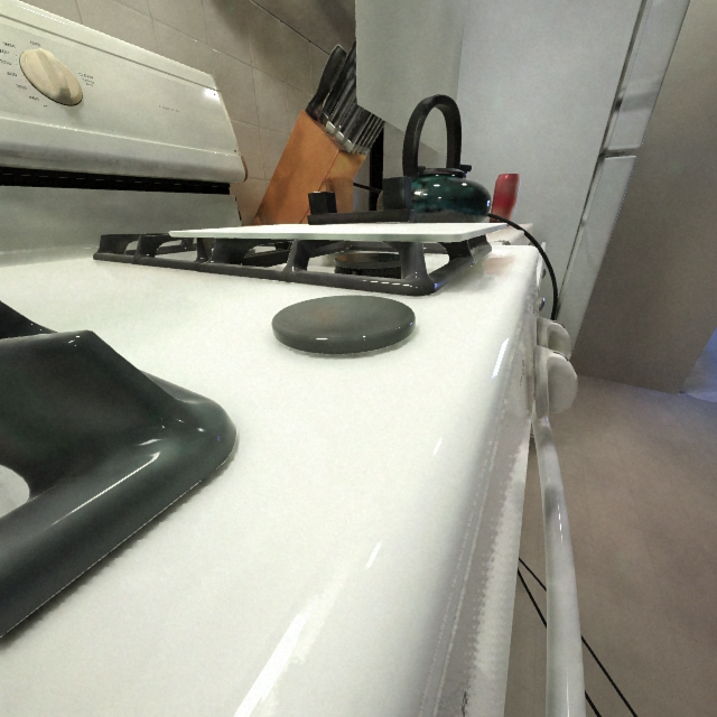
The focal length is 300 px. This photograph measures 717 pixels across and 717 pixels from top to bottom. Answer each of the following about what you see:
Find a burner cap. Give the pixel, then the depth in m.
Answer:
[332,335], 0.111 m

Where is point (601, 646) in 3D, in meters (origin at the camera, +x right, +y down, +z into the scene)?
(0.598, 0.711, 0.734)

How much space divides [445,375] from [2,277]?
42.4 cm

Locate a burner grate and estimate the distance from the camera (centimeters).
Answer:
(234, 257), 28.6 centimeters

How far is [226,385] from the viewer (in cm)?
9.4

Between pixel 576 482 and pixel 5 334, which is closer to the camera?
pixel 5 334

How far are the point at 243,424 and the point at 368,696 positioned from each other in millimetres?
58

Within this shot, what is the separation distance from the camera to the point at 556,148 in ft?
2.933

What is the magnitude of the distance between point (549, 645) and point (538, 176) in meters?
1.165

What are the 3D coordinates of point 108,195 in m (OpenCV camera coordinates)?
(-0.370, -0.241, 0.439)

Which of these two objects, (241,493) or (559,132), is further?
(559,132)

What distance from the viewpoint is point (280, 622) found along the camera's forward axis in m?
0.037

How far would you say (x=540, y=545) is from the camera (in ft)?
3.136

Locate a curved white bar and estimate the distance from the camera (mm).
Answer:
(567, 627), 155 mm

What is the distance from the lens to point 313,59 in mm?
825

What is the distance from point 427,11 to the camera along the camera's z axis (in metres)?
0.610

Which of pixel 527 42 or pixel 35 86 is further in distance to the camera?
pixel 527 42

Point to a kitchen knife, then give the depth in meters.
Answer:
(324, 120), 0.603 meters

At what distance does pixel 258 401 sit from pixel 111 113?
0.546m

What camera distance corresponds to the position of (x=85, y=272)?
298 mm

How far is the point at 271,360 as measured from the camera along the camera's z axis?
0.110m
